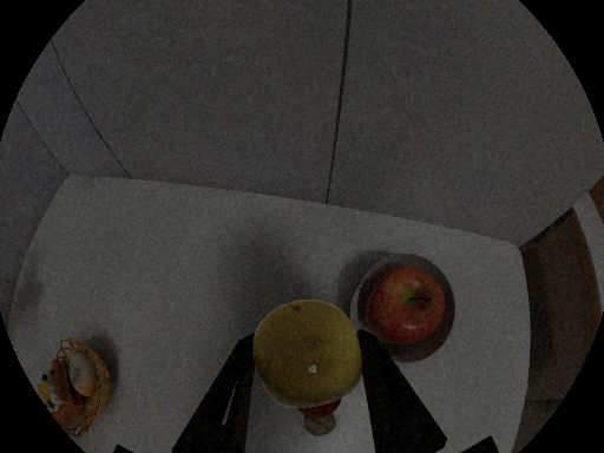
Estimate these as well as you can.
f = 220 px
[request] Say which is nearer to the lens: pixel (263, 144) or the red apple at (392, 320).
[reply] The red apple at (392, 320).
[request] Distance of the wicker basket at (92, 353) from the lens?
[reply] 5.8 inches.
[request] Is pixel (387, 151) nearer the camera than pixel (231, 254), or is it the reverse?
[reply] Pixel (387, 151).
[request] Kindly provide the distance between the red apple at (392, 320) and the wicker basket at (92, 353).
[reply] 14.0 inches.
[request] Report the point-to-point distance between pixel (263, 144) and pixel (422, 217).
[reply] 9.4 inches.
